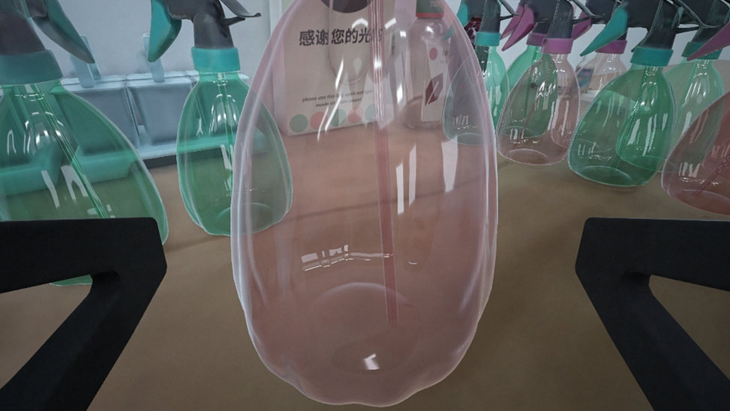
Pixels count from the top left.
1. Is the camera more than 20 centimetres away from the pink spray bottle near (x=355, y=295)?
a. No b. Yes
a. No
2. If you measured straight from the spot at (x=224, y=65) to the pink spray bottle near (x=355, y=295) with a ruler, what would you get?
a. 31.0 centimetres b. 43.9 centimetres c. 21.9 centimetres d. 15.4 centimetres
c. 21.9 centimetres
3. What is the direct line distance between the spot at (x=215, y=62) and the spot at (x=600, y=240)?
a. 11.3 centimetres b. 53.7 centimetres c. 24.6 centimetres
c. 24.6 centimetres
4. Camera distance of the green spray bottle near (x=620, y=124)?
a. 62.7 centimetres b. 33.3 centimetres
b. 33.3 centimetres
5. how far the green spray bottle near (x=620, y=124) from the spot at (x=646, y=363)
a. 35.4 centimetres b. 20.9 centimetres
a. 35.4 centimetres
